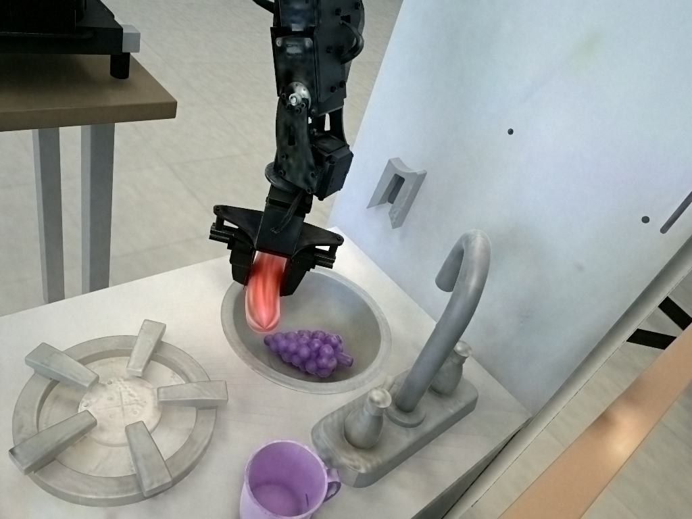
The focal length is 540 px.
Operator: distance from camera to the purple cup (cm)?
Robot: 37.2 cm
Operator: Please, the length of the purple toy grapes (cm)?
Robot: 9.0 cm
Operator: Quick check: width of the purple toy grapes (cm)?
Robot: 3.9 cm
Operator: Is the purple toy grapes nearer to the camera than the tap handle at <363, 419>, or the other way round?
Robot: the tap handle
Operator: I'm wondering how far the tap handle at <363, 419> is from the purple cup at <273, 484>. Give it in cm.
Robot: 7.6 cm
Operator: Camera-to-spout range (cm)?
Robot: 38.2 cm
